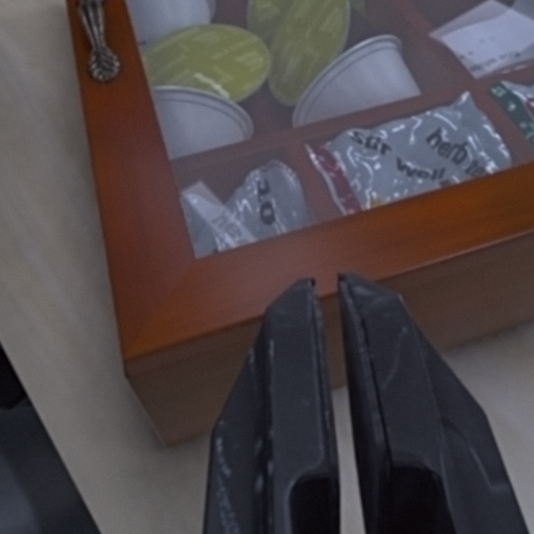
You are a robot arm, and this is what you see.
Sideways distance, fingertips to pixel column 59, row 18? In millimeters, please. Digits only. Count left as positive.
125
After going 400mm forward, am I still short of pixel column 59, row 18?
no
